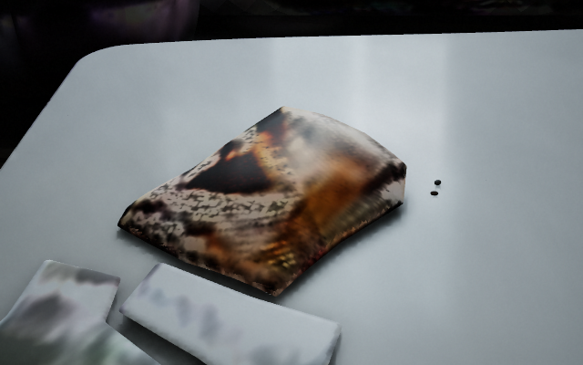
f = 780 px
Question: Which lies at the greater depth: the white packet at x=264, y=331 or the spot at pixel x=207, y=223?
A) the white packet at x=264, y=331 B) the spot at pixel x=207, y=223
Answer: B

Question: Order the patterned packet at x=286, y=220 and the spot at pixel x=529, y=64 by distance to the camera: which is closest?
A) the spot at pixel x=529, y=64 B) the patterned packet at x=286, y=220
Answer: B

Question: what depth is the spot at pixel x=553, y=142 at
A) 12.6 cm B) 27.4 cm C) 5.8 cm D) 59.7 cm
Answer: D

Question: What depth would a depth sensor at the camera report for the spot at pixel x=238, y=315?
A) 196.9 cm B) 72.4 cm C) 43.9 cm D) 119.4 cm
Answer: C

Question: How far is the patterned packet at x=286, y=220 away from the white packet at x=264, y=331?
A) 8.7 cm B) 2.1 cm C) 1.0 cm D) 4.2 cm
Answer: A

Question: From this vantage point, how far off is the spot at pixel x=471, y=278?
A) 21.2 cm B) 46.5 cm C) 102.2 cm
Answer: B

